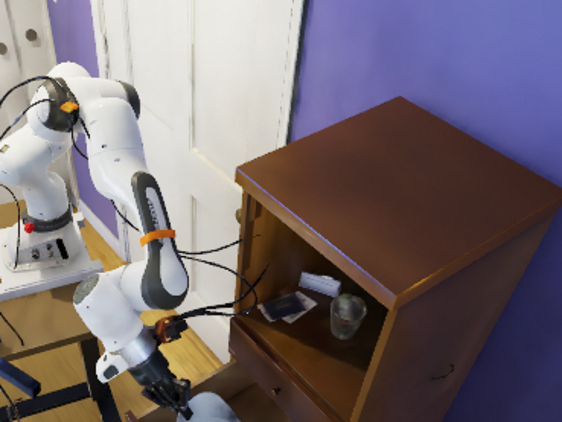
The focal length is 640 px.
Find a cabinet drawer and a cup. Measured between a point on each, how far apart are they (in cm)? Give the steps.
Cabinet drawer: pixel (245, 354), depth: about 139.5 cm
Cup: pixel (349, 310), depth: about 133.2 cm
Gap across the image: about 23.3 cm
Depth gap = 139.5 - 133.2 = 6.3 cm
Distance = sqrt(gap across the image^2 + depth gap^2) = sqrt(23.3^2 + 6.3^2) = 24.1 cm
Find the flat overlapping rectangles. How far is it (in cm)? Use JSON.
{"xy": [284, 308], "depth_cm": 137.7}
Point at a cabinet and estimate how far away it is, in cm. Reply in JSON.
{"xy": [399, 182], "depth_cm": 106.5}
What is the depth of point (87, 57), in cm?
241.9
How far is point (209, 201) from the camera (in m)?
2.122
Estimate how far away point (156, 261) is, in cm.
115.5
